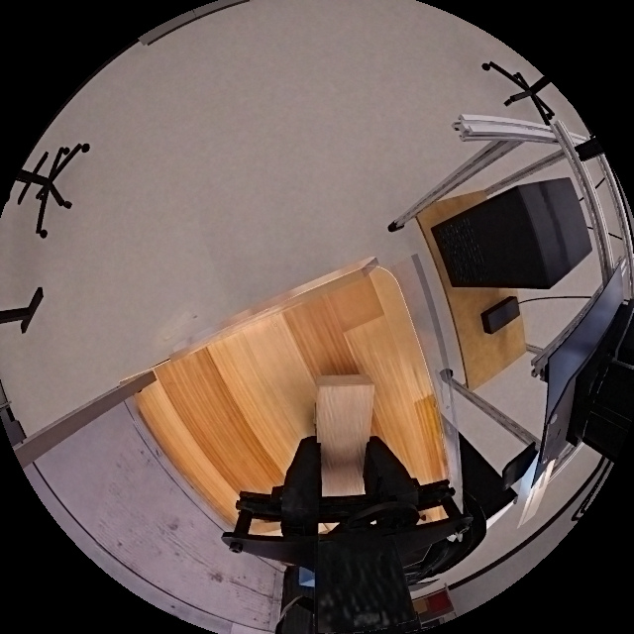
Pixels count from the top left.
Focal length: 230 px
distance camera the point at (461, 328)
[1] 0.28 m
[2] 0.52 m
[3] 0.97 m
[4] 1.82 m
[2] 0.52 m
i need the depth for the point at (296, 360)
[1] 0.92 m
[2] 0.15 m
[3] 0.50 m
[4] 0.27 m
[2] 0.15 m
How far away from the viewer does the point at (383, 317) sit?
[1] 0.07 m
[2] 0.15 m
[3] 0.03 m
[2] 0.15 m
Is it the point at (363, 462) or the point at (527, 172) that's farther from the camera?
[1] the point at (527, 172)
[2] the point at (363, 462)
[1] the point at (527, 172)
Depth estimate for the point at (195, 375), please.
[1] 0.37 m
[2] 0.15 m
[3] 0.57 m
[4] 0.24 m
[2] 0.15 m
